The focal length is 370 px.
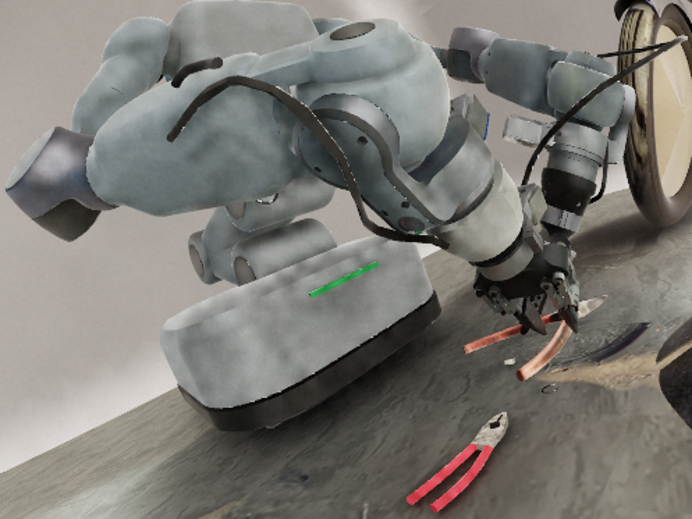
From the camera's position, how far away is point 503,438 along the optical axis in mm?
367

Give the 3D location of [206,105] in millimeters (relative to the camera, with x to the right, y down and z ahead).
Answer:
(-82, -93, 195)

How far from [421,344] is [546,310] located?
0.942 feet

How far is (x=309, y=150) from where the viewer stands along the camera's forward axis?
0.192 m

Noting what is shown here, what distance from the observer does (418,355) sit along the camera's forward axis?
2.424 ft

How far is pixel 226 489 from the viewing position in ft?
1.513

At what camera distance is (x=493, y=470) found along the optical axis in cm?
32.1

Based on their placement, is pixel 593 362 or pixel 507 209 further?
pixel 593 362

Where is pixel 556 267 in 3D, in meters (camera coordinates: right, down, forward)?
(0.166, 0.005, 0.257)

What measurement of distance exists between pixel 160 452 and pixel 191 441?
0.273 feet

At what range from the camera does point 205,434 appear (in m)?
0.705

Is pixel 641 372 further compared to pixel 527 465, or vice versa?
pixel 641 372

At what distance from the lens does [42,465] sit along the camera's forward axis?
756mm

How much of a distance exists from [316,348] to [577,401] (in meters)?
0.395

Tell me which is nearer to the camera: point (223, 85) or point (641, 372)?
point (223, 85)

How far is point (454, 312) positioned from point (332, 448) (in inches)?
21.50

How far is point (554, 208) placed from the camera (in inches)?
14.02
